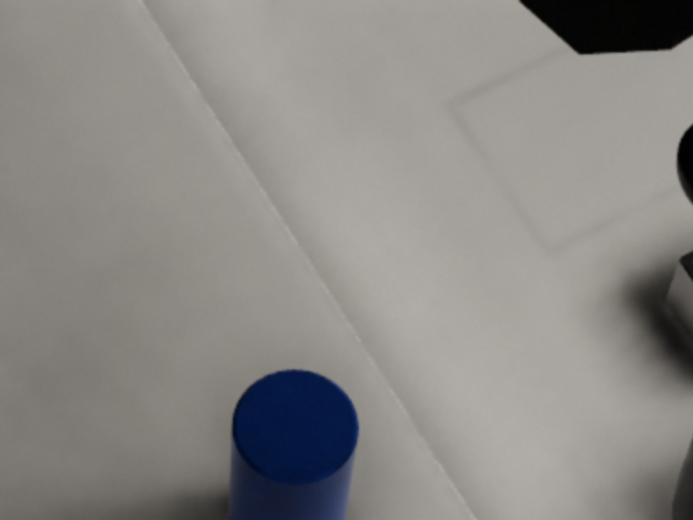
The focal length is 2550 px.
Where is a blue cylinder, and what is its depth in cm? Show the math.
Pixel: (287, 482)
Opposite edges: (229, 477), (351, 482)
Size in pixels = √((351 - 229)² + (482 - 477)²) = 122 px
Physical size ≈ 1.6 cm
Depth = focal length × physical size / size in pixels = 2550 × 1.6 / 122 = 33.4 cm
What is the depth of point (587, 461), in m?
0.379
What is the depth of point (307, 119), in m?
0.400
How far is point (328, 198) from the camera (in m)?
0.395
